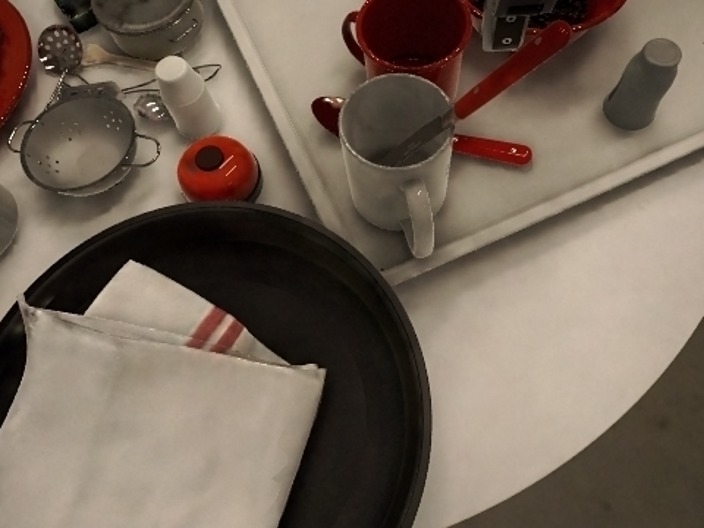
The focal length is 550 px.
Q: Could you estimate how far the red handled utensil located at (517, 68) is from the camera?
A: 12.4 in
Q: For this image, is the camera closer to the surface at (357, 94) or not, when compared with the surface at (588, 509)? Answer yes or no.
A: Yes
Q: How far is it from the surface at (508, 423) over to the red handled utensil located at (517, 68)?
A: 9.5 in
